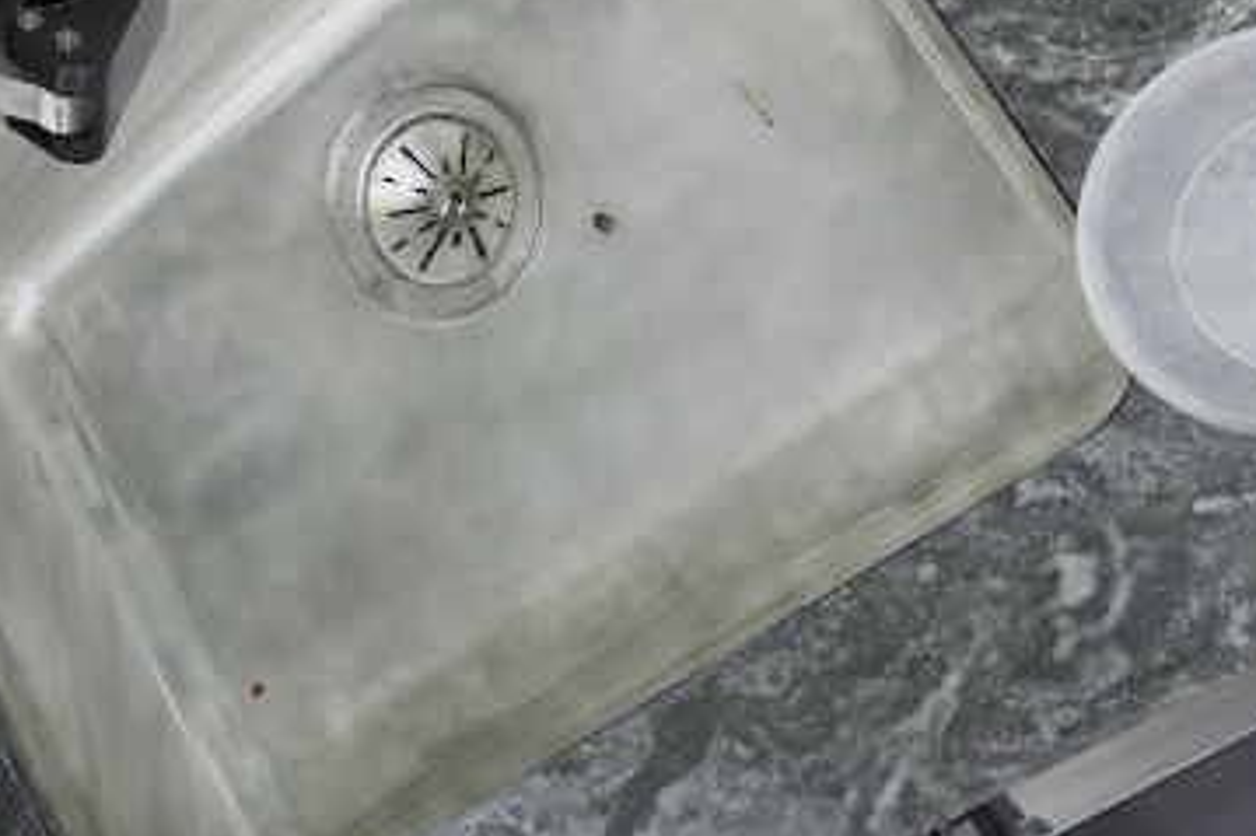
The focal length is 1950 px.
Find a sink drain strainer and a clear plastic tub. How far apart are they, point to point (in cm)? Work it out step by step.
Sink drain strainer: at (467, 215), depth ≈ 96.7 cm
Clear plastic tub: at (1243, 215), depth ≈ 62.5 cm
Gap across the image ≈ 23.2 cm
Depth gap = 96.7 - 62.5 = 34.2 cm
Distance = √(gap across the image² + depth gap²) = √(23.2² + 34.2²) = 41.3 cm
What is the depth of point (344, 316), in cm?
98.1
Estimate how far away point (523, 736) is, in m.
0.931
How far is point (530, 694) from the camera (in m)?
0.928
